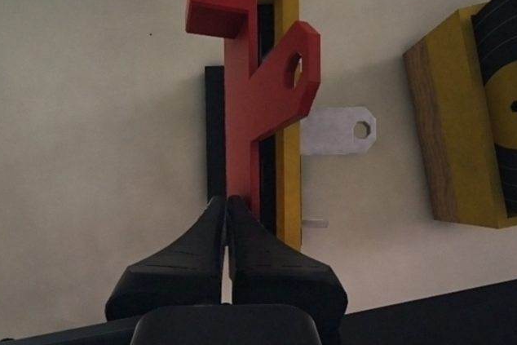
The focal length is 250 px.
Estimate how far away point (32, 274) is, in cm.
27.1
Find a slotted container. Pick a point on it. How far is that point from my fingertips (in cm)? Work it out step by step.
Where the fingertips would meet: pixel (227, 211), depth ≈ 12.3 cm
Slotted container: pixel (448, 127), depth ≈ 21.5 cm
Ahead = object depth - fingertip depth = 21.5 - 12.3 = 9.2 cm
Right of the fingertips ≈ 19.0 cm
Down from the fingertips ≈ -6.8 cm
Total distance = √(ahead² + right² + down²) = √(9.2² + 19.0² + (-6.8)²) = 22.2 cm
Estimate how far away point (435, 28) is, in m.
0.207
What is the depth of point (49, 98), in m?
0.262
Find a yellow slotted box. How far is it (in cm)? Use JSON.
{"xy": [255, 139], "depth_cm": 10.3}
